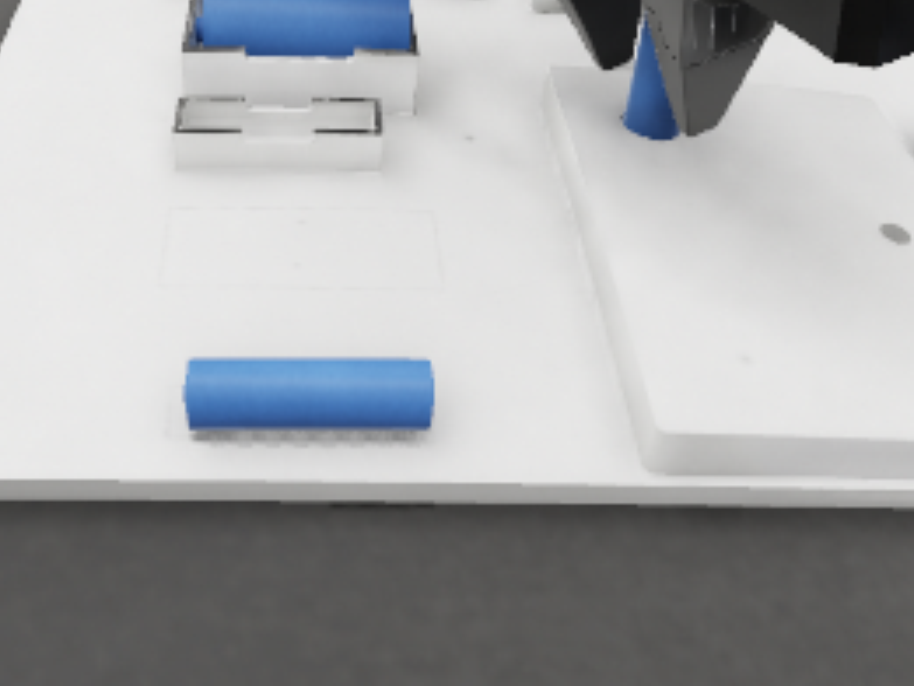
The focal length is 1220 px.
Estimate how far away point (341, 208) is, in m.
0.304
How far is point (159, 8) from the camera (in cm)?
37.8
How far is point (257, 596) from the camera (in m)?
0.232
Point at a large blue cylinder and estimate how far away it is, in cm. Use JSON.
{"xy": [313, 22], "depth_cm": 31.9}
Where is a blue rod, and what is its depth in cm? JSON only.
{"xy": [320, 407], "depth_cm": 24.2}
